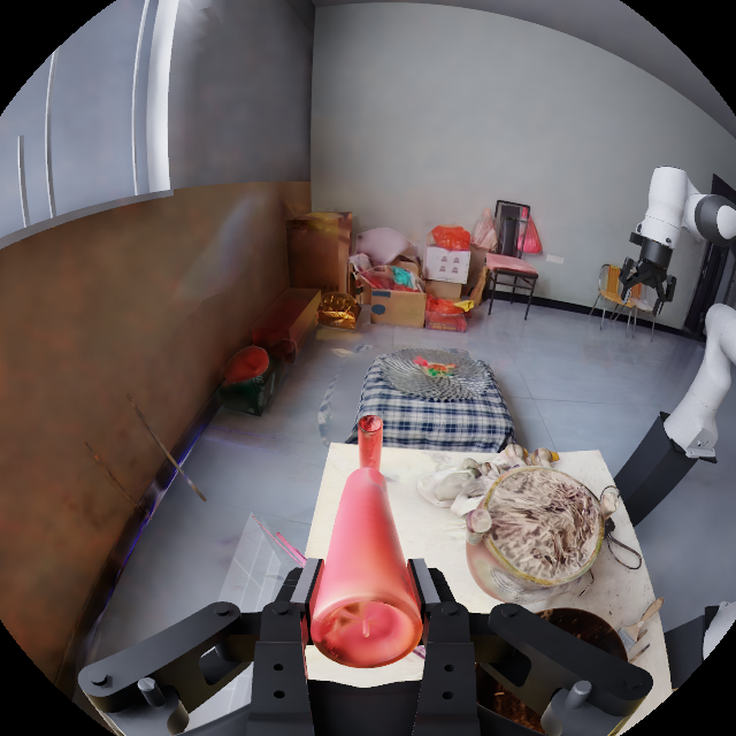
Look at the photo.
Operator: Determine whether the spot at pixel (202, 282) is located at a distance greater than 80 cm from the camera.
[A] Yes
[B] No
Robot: [A] Yes
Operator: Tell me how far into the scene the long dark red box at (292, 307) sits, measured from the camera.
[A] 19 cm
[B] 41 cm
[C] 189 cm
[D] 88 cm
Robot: [C] 189 cm
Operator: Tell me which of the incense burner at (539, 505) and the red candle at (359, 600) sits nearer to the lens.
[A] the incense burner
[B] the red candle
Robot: [B] the red candle
